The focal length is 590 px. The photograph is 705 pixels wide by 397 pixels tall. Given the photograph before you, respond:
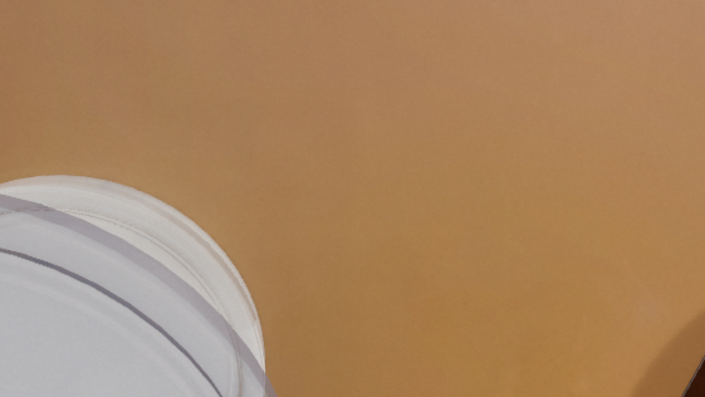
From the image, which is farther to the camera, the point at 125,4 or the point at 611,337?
the point at 611,337

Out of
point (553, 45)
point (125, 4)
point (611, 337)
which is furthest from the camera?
point (611, 337)

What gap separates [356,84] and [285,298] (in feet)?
0.217

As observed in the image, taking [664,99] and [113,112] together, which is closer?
[113,112]

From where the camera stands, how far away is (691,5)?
0.604ft

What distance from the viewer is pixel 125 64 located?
159 millimetres

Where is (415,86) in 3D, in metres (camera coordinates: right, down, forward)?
(0.016, -0.031, 0.175)

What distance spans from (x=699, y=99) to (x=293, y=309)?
131mm

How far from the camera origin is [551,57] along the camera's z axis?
18.0cm

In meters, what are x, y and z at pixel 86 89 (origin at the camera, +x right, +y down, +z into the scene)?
(-0.074, -0.030, 0.158)

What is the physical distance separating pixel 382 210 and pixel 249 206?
1.56 inches

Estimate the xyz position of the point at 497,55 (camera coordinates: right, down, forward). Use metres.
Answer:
(0.038, -0.039, 0.177)

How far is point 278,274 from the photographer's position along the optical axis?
178 mm

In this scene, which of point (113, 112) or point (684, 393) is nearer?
point (113, 112)

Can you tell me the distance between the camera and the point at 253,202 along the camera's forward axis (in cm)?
17.3

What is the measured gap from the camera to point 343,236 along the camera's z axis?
0.179m

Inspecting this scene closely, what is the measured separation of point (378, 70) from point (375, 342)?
0.270 feet

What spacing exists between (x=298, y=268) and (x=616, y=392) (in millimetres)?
114

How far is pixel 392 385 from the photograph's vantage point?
7.55 inches

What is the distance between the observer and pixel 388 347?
18.9 centimetres

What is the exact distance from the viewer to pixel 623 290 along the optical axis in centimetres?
19.8

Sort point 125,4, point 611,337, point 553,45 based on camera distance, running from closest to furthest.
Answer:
1. point 125,4
2. point 553,45
3. point 611,337

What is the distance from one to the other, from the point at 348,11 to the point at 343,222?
0.192 feet
